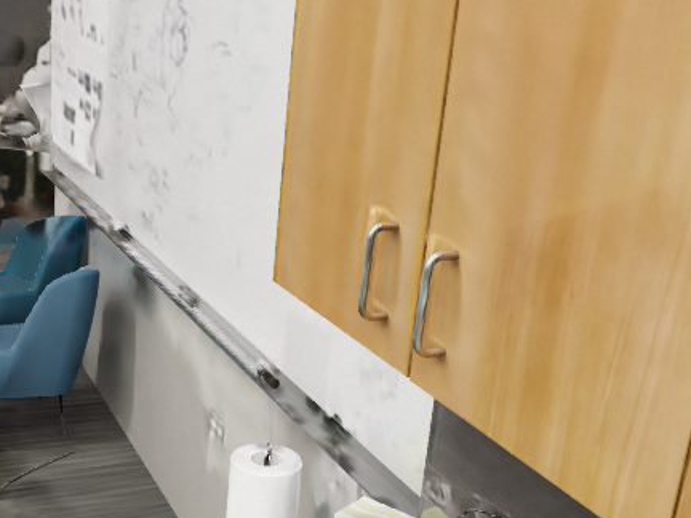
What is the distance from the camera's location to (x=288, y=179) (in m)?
1.172

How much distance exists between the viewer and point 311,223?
111.9 cm

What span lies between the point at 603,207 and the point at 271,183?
168.6cm

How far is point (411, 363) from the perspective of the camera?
929 mm

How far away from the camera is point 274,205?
2.312 m

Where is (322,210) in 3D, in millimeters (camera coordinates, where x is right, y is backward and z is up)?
(-27, -1092, 57)

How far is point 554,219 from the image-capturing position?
737mm

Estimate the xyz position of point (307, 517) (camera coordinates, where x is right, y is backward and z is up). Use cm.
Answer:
(-9.2, -224.4, -63.5)

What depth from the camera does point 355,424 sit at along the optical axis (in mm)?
1972

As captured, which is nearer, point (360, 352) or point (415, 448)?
point (415, 448)

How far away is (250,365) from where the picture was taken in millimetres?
2397

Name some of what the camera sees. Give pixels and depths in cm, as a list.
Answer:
- cabinet door [389,16]: 94.7 cm

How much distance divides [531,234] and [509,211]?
3.5 centimetres

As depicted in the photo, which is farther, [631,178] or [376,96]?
[376,96]

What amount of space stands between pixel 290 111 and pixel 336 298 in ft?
0.839

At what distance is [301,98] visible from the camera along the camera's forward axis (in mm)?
1132

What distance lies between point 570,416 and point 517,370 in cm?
7.1
